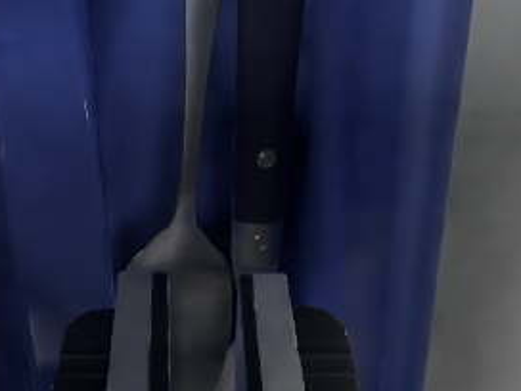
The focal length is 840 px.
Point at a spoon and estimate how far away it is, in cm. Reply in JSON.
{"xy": [253, 131], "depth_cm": 17.7}
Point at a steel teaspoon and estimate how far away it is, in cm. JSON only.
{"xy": [203, 349], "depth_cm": 20.5}
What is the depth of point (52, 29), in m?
0.15
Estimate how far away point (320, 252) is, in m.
0.19
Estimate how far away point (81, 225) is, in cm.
18.7
